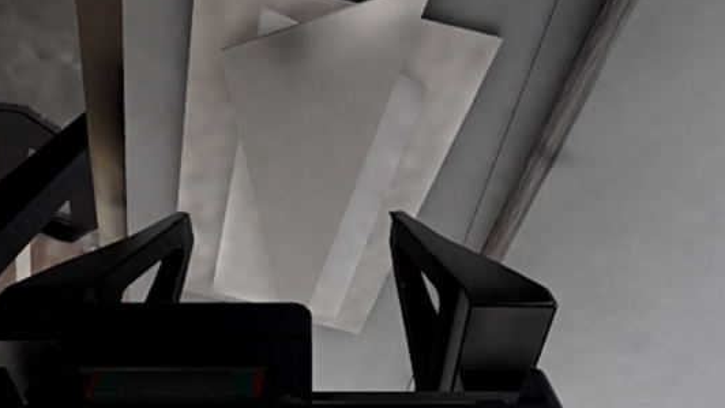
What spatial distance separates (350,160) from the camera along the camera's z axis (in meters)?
0.198

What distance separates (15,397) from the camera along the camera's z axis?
7.7 cm

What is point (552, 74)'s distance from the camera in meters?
0.198

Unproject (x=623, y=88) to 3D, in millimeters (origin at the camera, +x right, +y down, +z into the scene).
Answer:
(101, -48, 186)

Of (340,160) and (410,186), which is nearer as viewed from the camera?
(340,160)

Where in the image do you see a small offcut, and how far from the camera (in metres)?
(401, 96), 0.188 metres

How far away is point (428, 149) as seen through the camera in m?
0.209

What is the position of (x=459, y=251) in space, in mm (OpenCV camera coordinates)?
(25, 12, 124)

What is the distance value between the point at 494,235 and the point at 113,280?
18.5cm

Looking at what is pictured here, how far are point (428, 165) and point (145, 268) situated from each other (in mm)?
136

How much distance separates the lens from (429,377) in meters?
0.128

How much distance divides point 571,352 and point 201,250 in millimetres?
214

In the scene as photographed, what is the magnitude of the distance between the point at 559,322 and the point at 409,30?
179mm

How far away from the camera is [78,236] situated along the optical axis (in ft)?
4.252

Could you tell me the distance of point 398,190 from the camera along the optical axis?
220 mm

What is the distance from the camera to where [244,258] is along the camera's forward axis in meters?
0.228

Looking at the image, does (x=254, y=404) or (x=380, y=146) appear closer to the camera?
(x=254, y=404)

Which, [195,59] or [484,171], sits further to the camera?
[484,171]
